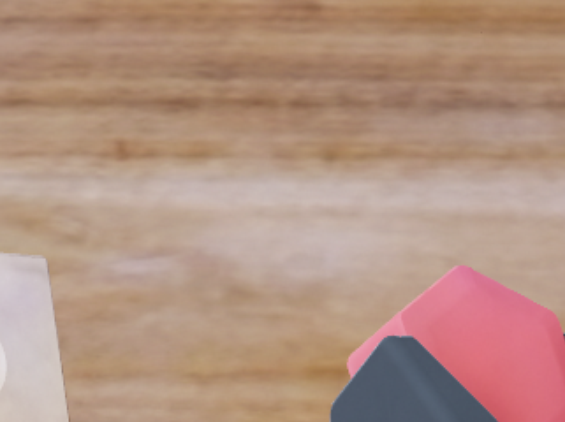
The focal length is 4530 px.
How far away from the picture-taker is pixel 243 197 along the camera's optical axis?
0.783 meters

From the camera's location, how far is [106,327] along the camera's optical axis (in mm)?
763

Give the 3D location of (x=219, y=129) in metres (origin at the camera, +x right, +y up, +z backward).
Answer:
(-0.011, 0.014, -0.795)

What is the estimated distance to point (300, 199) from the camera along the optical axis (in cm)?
78.1

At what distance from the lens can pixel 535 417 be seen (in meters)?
0.499

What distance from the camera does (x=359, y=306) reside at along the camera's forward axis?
0.762 meters

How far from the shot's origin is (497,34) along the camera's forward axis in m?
0.808

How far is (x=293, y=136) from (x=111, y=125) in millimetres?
32

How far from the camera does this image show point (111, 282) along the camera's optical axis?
2.527ft

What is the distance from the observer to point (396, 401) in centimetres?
48.9

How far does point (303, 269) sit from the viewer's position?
76.9cm

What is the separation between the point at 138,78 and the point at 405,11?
5.0cm

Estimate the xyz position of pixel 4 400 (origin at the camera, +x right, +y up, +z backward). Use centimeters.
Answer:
(-3.5, -2.4, -56.3)

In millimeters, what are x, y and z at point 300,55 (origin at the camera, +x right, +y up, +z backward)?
(3, 28, -808)
